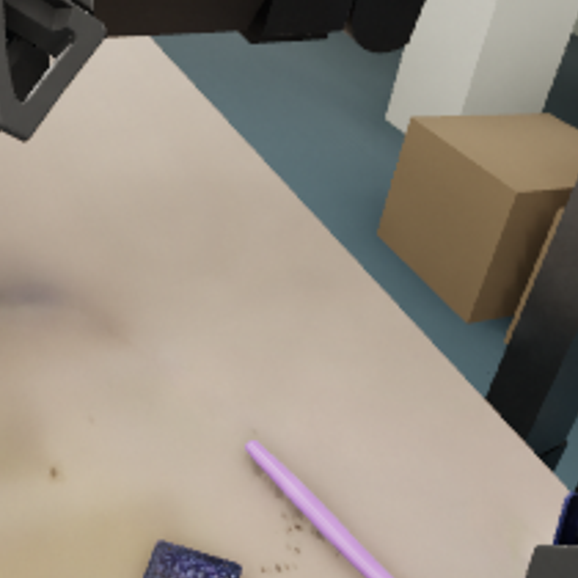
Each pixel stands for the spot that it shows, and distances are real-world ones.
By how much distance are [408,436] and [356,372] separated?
0.192 feet

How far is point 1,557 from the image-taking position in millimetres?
360

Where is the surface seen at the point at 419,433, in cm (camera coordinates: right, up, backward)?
(8.1, -8.7, -48.5)

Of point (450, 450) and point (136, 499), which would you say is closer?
point (136, 499)

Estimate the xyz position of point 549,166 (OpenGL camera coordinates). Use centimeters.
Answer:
(65.1, 31.6, -185.6)

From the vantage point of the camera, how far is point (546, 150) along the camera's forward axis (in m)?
1.951

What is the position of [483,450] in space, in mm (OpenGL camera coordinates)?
(120, -96, -484)

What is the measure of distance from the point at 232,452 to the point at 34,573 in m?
0.125

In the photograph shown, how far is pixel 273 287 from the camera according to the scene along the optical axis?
1.904ft

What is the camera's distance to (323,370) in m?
0.514

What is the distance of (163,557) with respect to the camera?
368mm

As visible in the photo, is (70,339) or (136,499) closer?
(136,499)

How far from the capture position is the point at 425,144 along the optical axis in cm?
193.7

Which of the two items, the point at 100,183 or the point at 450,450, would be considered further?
the point at 100,183

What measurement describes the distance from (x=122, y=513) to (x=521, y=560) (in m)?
0.213

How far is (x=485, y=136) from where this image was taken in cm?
195.2

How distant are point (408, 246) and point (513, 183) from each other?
1.333 ft

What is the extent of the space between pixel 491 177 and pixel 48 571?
1.563 m

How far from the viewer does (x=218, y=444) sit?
0.443 meters

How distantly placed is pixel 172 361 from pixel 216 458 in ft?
0.267

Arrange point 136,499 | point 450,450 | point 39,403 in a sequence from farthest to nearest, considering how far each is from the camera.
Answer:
point 450,450 > point 39,403 > point 136,499

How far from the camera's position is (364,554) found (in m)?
0.395

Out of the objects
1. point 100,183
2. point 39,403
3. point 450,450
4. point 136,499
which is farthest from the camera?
point 100,183
